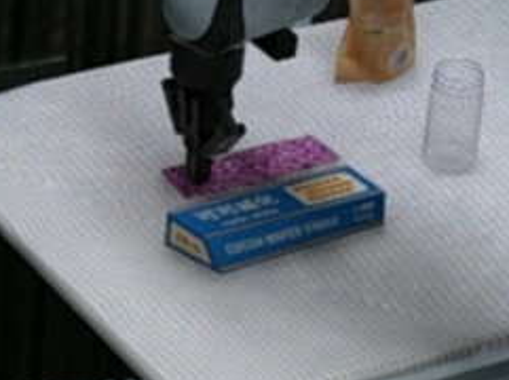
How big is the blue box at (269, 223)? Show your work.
Actual span ≈ 22.9 cm
Edges: (172, 249), (386, 192)
Apparent span = √((386 - 172)² + (249 - 192)²) = 221 px
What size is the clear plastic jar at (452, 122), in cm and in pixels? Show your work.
Actual span ≈ 11.6 cm
Edges: (447, 170), (460, 61)
Apparent span = √((460 - 447)² + (170 - 61)²) = 110 px
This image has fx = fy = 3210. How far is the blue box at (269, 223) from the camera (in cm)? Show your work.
Depth = focal length · actual span / apparent span = 3210 · 22.9 / 221 = 332.6 cm
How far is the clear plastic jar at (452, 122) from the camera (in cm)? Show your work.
Depth = focal length · actual span / apparent span = 3210 · 11.6 / 110 = 338.5 cm
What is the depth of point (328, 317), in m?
3.109
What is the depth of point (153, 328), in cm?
307.2
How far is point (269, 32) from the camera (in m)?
3.227
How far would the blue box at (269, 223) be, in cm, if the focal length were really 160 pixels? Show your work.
Depth = focal length · actual span / apparent span = 160 · 22.9 / 221 = 16.6 cm
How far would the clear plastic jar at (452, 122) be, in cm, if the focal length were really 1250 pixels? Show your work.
Depth = focal length · actual span / apparent span = 1250 · 11.6 / 110 = 131.8 cm
